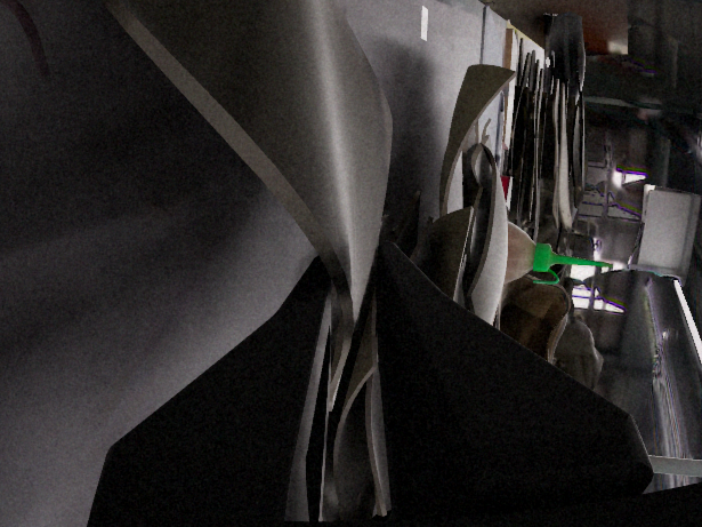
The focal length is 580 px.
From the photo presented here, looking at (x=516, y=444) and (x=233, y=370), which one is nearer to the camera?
(x=516, y=444)

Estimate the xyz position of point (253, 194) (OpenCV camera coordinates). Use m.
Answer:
(-0.030, -0.021, 0.177)

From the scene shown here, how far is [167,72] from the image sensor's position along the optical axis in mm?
68

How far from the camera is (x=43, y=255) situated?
10.2 cm

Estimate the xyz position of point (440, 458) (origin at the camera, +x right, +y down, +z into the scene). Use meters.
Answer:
(0.010, 0.022, 0.063)

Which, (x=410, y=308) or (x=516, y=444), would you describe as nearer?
(x=516, y=444)

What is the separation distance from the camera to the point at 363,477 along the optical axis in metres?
0.297

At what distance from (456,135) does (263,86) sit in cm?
20.2

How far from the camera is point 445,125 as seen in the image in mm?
431

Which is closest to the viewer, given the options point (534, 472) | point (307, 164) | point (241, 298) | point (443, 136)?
point (534, 472)

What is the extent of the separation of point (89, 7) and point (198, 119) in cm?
4.7

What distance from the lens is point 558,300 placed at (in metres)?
1.063

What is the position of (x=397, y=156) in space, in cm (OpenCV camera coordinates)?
(2.6, -5.9, 31.9)

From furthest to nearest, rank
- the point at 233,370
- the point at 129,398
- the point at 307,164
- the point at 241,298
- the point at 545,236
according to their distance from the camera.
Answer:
the point at 545,236 → the point at 241,298 → the point at 129,398 → the point at 307,164 → the point at 233,370

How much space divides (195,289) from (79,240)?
47mm

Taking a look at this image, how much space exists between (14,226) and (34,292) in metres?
0.014

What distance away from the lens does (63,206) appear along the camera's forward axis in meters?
0.105

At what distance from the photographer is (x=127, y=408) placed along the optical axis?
13.3cm

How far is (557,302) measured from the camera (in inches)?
42.53

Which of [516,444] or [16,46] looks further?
[16,46]

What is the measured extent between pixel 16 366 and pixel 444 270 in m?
0.181

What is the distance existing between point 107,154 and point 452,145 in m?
0.192

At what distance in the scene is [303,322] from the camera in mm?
87
